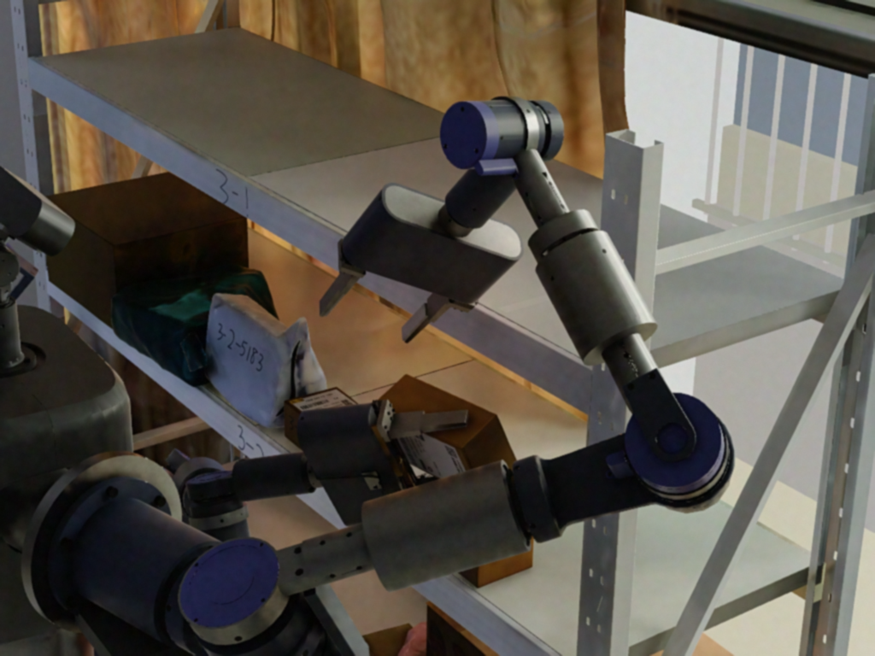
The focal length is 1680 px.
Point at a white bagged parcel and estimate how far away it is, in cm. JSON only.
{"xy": [252, 383], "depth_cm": 234.7}
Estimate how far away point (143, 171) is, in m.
2.922
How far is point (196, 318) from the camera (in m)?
2.446
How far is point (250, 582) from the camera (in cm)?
138.8
